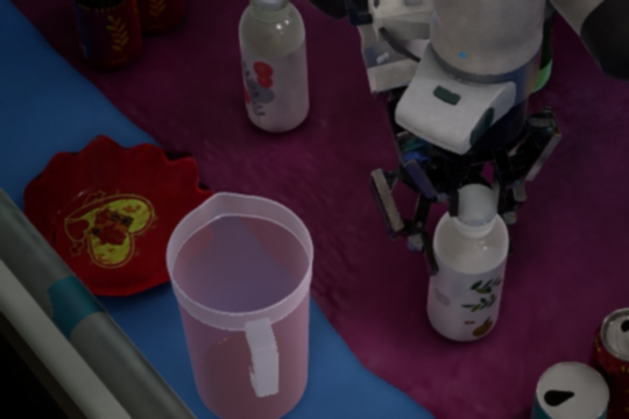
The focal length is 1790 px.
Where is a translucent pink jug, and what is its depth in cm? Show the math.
Location: (219, 276)
Endpoints: (178, 305), (308, 305)
Span in the image = 308 - 178 = 130 px
Real span: about 11.2 cm
Distance = focal length * real span / span in the image = 1790 * 11.2 / 130 = 154.2 cm
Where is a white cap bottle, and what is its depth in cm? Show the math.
Location: (280, 104)
Endpoints: (242, 69), (306, 65)
Span in the image = sqrt((306 - 242)^2 + (69 - 65)^2) = 64 px
Real span: about 6.4 cm
Distance = focal length * real span / span in the image = 1790 * 6.4 / 64 = 179.0 cm
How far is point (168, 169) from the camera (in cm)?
179.7
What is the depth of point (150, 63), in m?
1.91
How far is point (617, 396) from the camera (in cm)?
159.4
